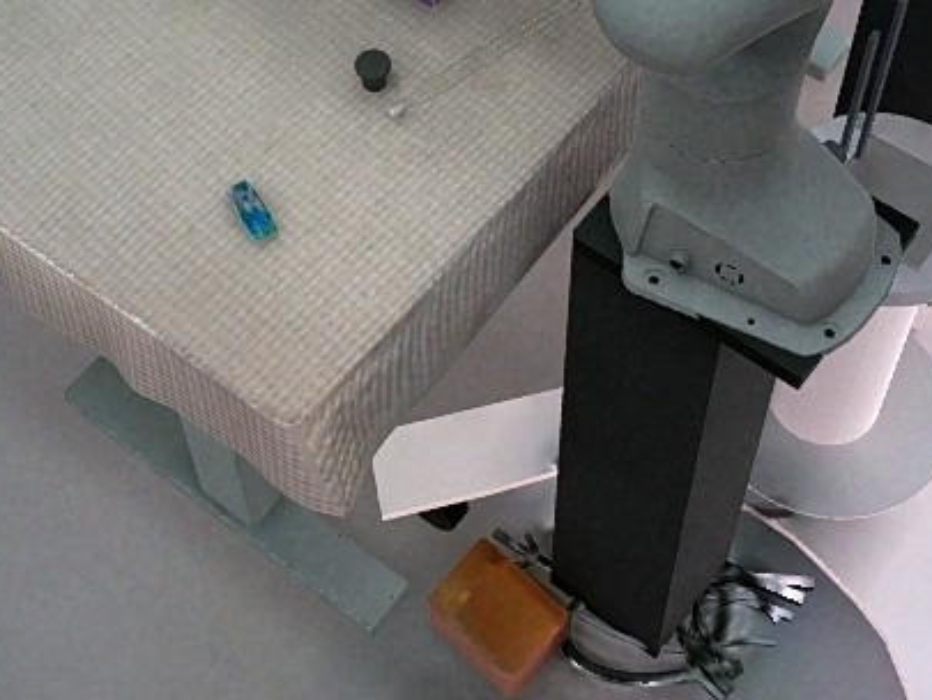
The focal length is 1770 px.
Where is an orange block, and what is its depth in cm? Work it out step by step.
Position in the image: (537, 625)
Endpoints: (448, 573), (547, 662)
Span in the image = √((547 - 448)² + (662 - 573)²) = 133 px
True span ≈ 14.0 cm
Depth = focal length · true span / span in the image = 1770 · 14.0 / 133 = 186.3 cm
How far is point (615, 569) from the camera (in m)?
1.81
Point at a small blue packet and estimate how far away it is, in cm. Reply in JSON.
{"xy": [256, 215], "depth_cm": 140.8}
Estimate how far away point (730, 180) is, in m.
1.25
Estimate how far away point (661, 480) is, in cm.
159.4
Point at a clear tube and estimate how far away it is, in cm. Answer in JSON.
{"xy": [447, 81], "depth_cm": 146.8}
